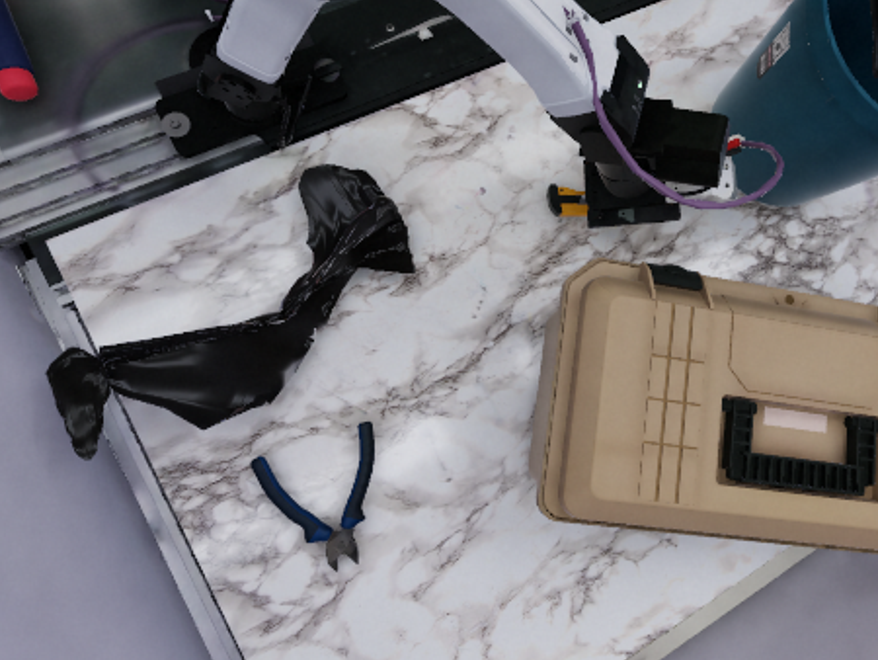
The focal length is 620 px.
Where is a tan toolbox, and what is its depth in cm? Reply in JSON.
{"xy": [683, 434], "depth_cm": 52.7}
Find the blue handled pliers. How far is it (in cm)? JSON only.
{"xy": [313, 526], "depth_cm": 64.2}
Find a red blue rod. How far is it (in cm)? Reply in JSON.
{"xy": [4, 51], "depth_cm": 63.8}
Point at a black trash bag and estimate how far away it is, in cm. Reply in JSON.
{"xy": [256, 366], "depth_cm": 62.4}
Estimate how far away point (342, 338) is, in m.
0.695
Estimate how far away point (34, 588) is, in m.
0.467
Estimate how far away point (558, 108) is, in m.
0.487
